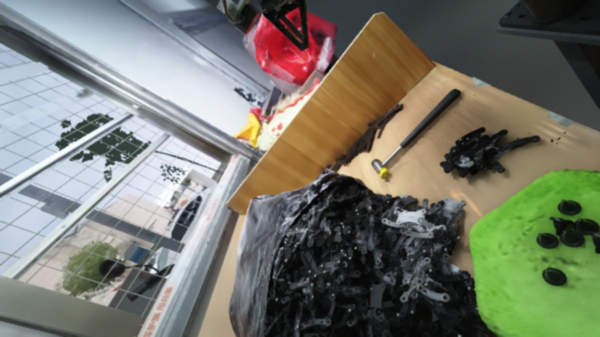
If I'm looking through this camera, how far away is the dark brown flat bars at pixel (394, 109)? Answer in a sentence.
It's about 0.623 meters away.
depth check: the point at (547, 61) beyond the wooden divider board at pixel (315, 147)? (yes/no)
yes
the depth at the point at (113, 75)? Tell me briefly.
0.922 meters, roughly.
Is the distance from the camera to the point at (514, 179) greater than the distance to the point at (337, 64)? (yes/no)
no
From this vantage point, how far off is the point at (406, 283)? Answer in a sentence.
I'd estimate 0.303 meters.
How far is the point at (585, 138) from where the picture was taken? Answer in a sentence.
I'd estimate 0.270 meters.
